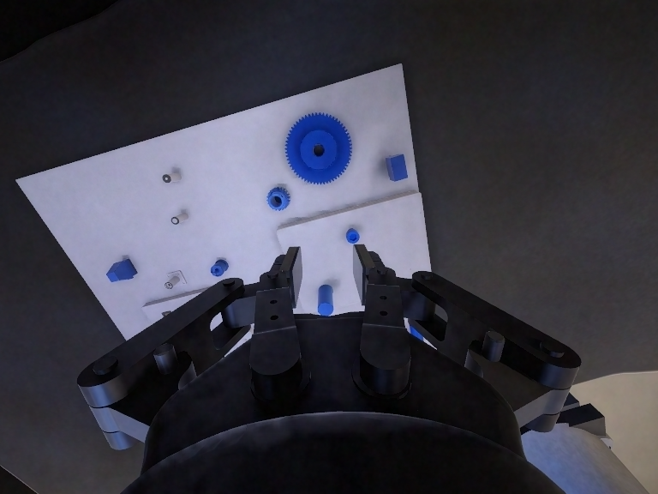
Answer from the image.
Find which of the blue peg near 322,295 and the small blue block near 120,270 is closer to the robot's fingertips. Reply in plain English. Answer: Pretty sure it's the blue peg.
Tell me the sideways distance I'd have to cover to line up with point 639,193. Reply in plain English. Answer: 13.3 in right, more or less.
Right or left: which way to slide the gripper toward point 337,274? Reply in plain English. Answer: Point 337,274? right.
Which way is point 590,325 from the gripper, left or right? Reply in plain English. Answer: right
up/down in my cam frame to face point 337,274
Reply in plain English. Answer: Go down.
